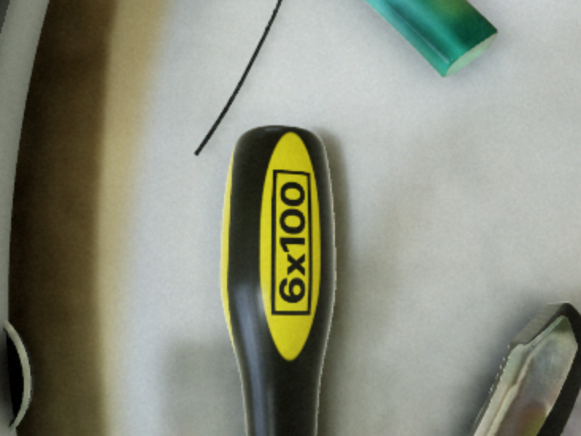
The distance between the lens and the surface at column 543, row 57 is 13 cm.
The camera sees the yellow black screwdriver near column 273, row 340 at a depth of 10 cm.
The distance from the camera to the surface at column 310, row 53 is 14 cm.
